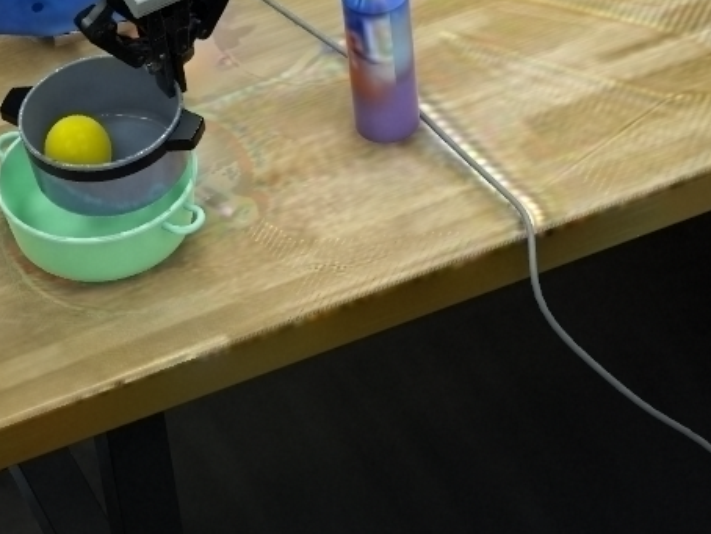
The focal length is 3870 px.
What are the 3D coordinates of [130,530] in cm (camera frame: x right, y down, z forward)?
(-18.4, 21.6, 317.5)

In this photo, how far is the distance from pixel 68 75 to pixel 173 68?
0.090 metres

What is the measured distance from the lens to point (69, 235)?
2950 mm

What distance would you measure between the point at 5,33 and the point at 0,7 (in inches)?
1.08

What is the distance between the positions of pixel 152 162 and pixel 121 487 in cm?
38.7

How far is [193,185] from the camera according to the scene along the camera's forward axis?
9.527 ft

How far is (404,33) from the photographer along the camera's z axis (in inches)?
115.76

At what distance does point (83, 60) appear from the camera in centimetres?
292.3

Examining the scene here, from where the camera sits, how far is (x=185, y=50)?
2.873 meters

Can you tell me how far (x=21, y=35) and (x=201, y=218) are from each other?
310 millimetres

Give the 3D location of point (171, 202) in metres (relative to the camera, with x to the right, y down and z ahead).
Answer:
(-0.141, -0.049, 2.968)

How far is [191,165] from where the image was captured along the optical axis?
9.585 feet

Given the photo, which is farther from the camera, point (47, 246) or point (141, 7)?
point (47, 246)

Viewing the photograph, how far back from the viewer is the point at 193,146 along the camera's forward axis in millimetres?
2854

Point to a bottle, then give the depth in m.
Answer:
(376, 27), 2.923 m

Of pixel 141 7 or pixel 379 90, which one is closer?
pixel 141 7

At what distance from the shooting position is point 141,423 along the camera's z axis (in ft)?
10.184
